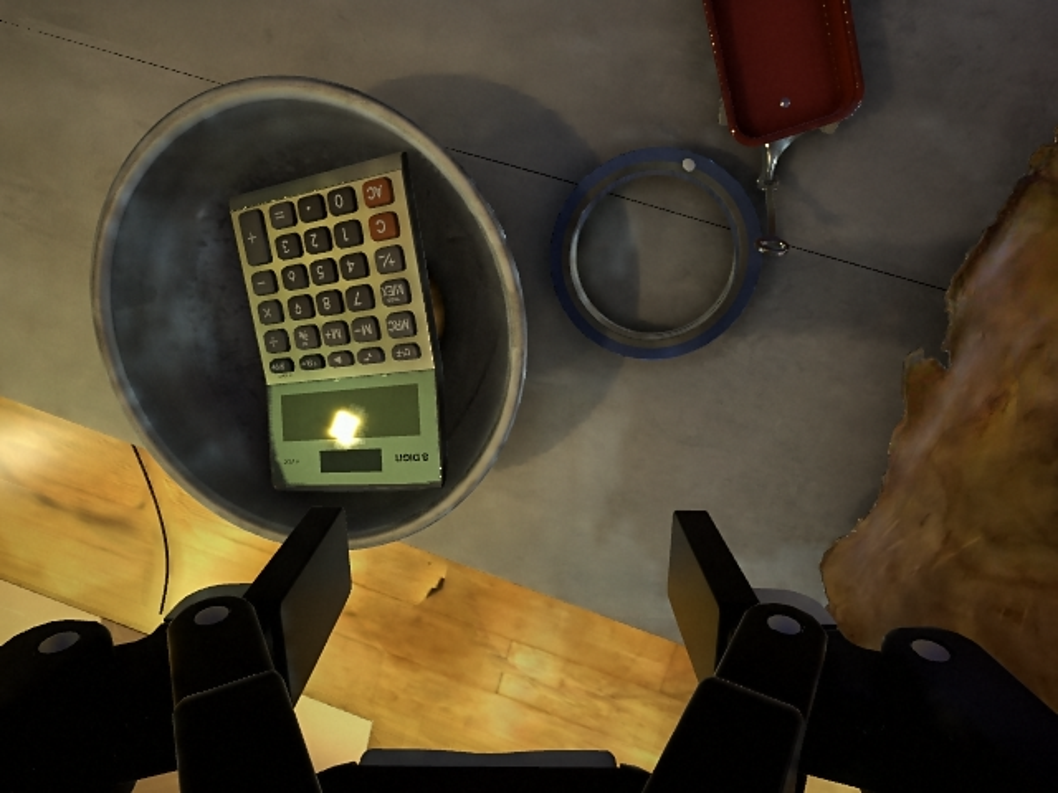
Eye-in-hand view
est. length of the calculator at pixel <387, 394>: 14.2 centimeters
